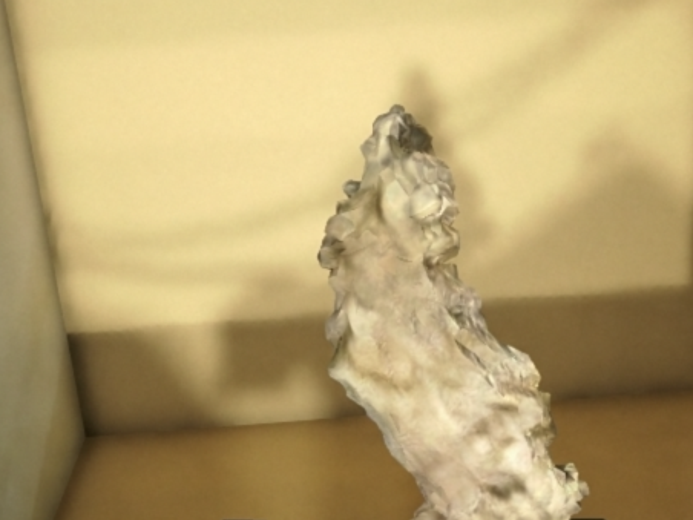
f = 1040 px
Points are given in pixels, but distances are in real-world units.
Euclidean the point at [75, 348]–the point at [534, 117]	18.2 cm
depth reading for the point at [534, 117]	34.6 cm
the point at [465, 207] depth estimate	35.8 cm
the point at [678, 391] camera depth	38.9 cm
